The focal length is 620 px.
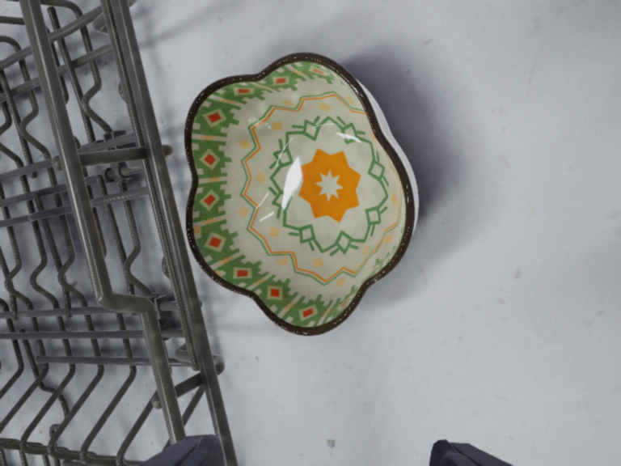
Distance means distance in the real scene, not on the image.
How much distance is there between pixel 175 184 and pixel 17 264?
0.472ft

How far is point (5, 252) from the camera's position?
402 millimetres

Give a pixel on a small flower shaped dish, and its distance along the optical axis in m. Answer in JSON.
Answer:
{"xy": [322, 175], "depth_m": 0.251}

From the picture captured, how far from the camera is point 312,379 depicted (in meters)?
0.281

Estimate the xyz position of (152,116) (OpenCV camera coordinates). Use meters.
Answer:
(-0.054, -0.040, 0.212)

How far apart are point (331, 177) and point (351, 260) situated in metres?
0.034

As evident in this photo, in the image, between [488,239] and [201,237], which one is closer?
[488,239]

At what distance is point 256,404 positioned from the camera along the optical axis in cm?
30.4

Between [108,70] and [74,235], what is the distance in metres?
0.100

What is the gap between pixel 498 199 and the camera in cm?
21.9

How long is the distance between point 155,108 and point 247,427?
0.540 ft

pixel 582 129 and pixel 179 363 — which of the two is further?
pixel 179 363

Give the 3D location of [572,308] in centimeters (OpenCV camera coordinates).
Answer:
(9.0, 2.6, 21.2)

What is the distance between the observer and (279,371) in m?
0.291

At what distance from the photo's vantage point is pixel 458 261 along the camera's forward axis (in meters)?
0.231

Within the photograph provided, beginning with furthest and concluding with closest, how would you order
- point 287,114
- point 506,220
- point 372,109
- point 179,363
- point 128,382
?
point 128,382 > point 179,363 > point 287,114 > point 506,220 > point 372,109

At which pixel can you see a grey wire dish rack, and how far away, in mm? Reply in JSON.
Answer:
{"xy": [119, 11], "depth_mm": 207}

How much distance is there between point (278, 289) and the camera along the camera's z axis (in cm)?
24.7

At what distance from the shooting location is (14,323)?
1.353 ft
